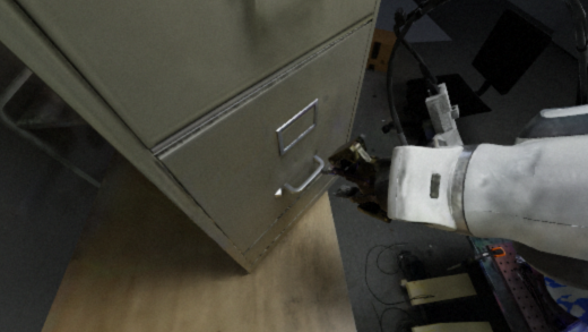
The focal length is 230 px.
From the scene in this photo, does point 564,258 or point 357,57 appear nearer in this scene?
point 564,258

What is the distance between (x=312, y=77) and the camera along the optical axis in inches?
12.30

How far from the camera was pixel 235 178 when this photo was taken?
11.91 inches

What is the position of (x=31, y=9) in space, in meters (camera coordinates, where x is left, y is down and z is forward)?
(0.116, -0.069, 0.122)

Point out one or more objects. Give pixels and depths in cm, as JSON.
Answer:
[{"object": "chair", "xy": [494, 64], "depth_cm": 147.8}]

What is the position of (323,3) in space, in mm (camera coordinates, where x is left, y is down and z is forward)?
(-35, -174, 256)

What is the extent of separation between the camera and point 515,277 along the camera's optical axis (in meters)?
0.619

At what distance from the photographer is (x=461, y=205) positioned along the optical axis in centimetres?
17.4

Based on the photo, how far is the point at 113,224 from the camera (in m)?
0.648

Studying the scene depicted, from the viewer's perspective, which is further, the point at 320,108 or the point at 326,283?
the point at 326,283

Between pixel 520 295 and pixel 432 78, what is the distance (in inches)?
31.58

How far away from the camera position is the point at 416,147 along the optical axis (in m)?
0.178

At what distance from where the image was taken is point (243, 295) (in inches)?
20.51

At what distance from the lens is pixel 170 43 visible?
0.169 meters

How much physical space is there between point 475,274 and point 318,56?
1.464 meters

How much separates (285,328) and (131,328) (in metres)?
0.321

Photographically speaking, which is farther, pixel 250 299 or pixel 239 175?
pixel 250 299

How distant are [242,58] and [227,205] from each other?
189 mm
